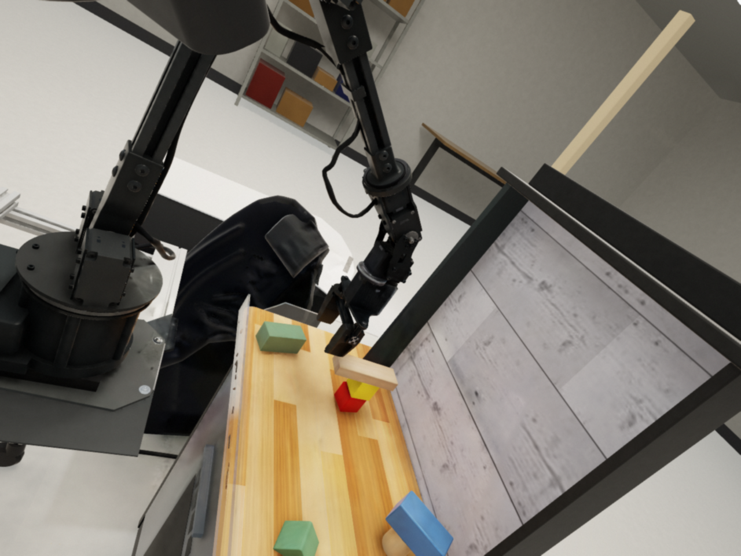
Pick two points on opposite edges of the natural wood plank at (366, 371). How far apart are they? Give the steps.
Actual size ≈ 9.2 cm
Edge pixels: (332, 361), (397, 381)
Size in the image = √((397 − 332)² + (381 − 361)²) = 68 px
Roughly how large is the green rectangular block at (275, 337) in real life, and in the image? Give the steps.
Actual size ≈ 7.0 cm
Edge pixels: (255, 335), (305, 341)
Size in the image = √((305 − 255)² + (341 − 335)²) = 50 px
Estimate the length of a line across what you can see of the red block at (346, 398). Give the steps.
Actual size ≈ 4.0 cm
Edge pixels: (337, 390), (358, 410)
Size in the image = √((358 − 337)² + (410 − 390)²) = 29 px
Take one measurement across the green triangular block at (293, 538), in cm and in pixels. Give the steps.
Actual size ≈ 3.9 cm
Edge pixels: (277, 538), (317, 538)
Size in the image = 317 − 277 = 40 px
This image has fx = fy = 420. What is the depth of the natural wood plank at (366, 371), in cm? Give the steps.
Depth = focal length × actual size / size in the image = 420 × 9.2 / 68 = 56.8 cm
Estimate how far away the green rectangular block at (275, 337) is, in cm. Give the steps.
Depth = focal length × actual size / size in the image = 420 × 7.0 / 50 = 58.8 cm
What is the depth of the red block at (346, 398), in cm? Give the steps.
Depth = focal length × actual size / size in the image = 420 × 4.0 / 29 = 57.9 cm
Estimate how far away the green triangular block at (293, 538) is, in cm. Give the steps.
Depth = focal length × actual size / size in the image = 420 × 3.9 / 40 = 41.0 cm
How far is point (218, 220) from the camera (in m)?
0.888
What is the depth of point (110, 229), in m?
0.322
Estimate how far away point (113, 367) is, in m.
0.375
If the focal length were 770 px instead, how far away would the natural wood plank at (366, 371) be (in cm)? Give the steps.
Depth = focal length × actual size / size in the image = 770 × 9.2 / 68 = 104.2 cm
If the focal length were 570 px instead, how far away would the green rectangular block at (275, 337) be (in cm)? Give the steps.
Depth = focal length × actual size / size in the image = 570 × 7.0 / 50 = 79.8 cm
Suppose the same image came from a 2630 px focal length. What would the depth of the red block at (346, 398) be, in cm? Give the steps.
Depth = focal length × actual size / size in the image = 2630 × 4.0 / 29 = 362.8 cm
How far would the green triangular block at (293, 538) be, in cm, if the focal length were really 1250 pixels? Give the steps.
Depth = focal length × actual size / size in the image = 1250 × 3.9 / 40 = 121.9 cm
